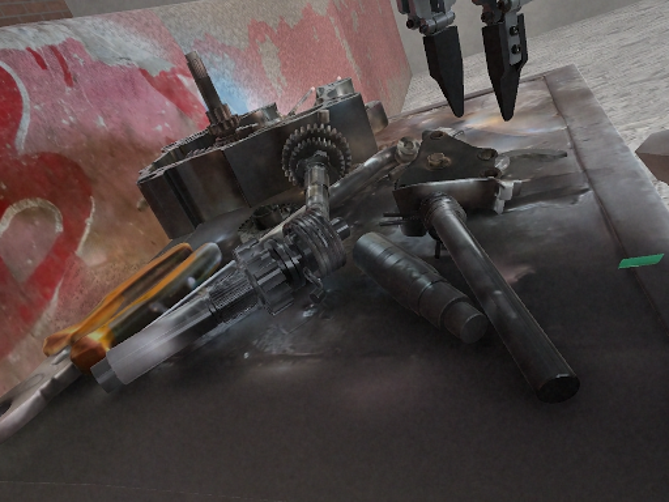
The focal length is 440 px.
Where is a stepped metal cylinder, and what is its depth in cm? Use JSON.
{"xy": [435, 300], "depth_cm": 19.1}
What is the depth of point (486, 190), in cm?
26.6
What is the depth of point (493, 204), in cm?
26.8
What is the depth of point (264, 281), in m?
0.243
